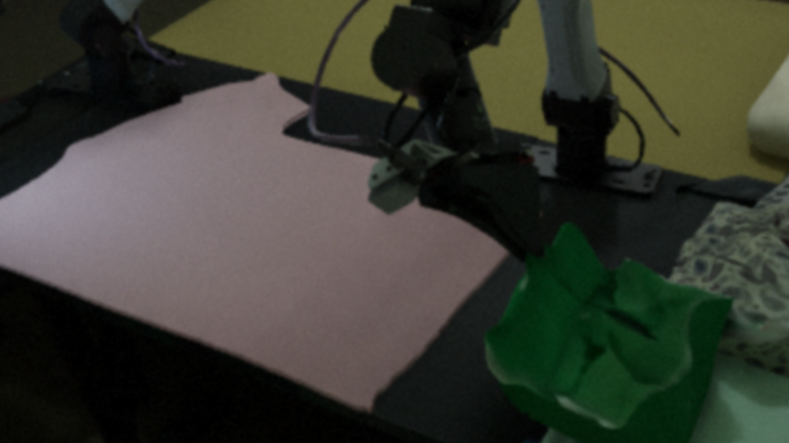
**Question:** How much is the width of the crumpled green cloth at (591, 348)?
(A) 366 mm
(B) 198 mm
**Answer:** B

